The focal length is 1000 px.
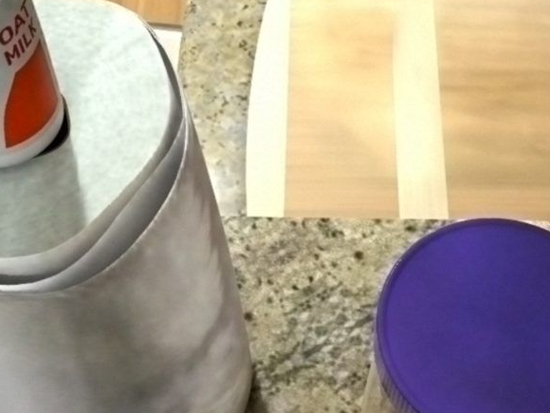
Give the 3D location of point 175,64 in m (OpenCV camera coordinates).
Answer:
(-0.115, -0.165, 1.160)

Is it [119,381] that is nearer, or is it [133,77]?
[133,77]

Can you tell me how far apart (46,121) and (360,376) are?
31.9cm

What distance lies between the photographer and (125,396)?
443 millimetres

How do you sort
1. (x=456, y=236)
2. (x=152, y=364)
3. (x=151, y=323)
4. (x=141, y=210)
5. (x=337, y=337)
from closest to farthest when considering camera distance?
1. (x=141, y=210)
2. (x=151, y=323)
3. (x=152, y=364)
4. (x=456, y=236)
5. (x=337, y=337)

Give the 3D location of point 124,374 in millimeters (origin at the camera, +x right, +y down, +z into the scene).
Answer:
(-63, 70, 424)

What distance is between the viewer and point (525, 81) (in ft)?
2.761

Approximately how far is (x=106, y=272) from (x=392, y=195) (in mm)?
461

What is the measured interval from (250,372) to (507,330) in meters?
0.203

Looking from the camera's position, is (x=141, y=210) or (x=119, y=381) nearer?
(x=141, y=210)

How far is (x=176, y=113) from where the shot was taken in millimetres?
396

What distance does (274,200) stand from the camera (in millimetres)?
789

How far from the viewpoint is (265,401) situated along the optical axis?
0.615 meters

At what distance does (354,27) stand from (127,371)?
20.68 inches

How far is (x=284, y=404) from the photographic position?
0.613 metres

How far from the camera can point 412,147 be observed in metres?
0.811

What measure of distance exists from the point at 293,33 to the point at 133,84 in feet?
1.648

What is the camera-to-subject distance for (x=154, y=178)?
372 mm

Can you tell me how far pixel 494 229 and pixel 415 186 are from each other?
315 mm

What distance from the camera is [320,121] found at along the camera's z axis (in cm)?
82.7

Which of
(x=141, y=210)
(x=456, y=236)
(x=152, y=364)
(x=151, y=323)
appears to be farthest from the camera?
(x=456, y=236)

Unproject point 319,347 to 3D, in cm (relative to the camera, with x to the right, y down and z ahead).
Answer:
(2.8, 8.8, 63.1)

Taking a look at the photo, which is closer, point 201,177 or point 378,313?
point 201,177
